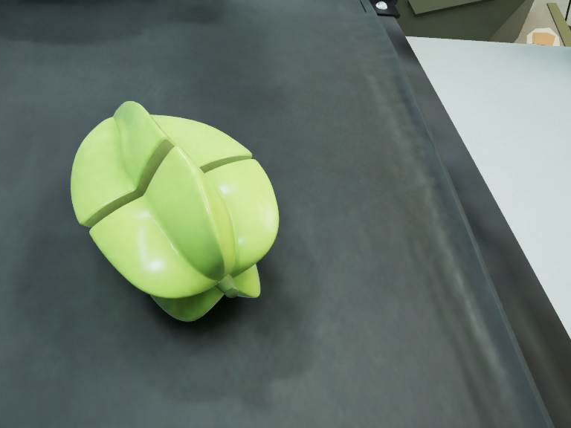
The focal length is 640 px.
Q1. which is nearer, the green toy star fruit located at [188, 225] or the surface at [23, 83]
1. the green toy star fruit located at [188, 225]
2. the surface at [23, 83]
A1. 1.

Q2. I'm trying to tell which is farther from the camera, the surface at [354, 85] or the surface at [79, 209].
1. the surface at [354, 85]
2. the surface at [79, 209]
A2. 1.

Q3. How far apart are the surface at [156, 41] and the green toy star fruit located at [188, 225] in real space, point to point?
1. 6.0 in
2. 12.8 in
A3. 1.

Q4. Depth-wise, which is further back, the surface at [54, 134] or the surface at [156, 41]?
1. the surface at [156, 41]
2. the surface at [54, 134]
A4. 1.

